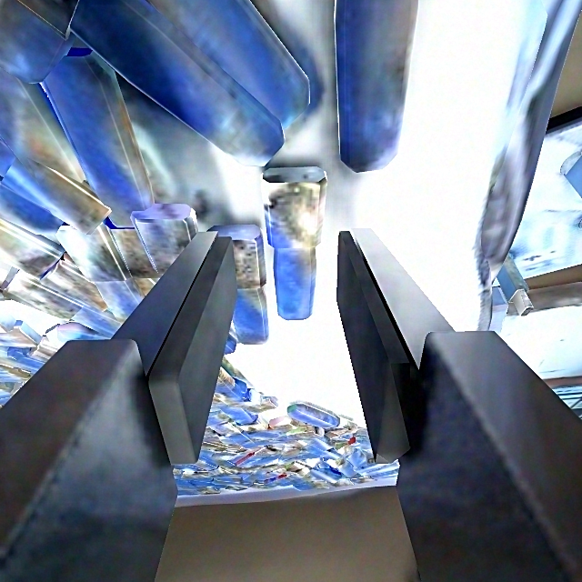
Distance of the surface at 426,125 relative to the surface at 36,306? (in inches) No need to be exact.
Approximately 4 in.
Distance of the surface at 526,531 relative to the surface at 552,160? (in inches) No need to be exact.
Approximately 11 in.
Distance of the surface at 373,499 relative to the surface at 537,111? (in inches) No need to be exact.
Approximately 13 in.
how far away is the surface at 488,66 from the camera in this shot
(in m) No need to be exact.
Approximately 0.06 m.
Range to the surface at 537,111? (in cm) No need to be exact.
Approximately 8 cm.
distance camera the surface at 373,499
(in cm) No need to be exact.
Approximately 31 cm.
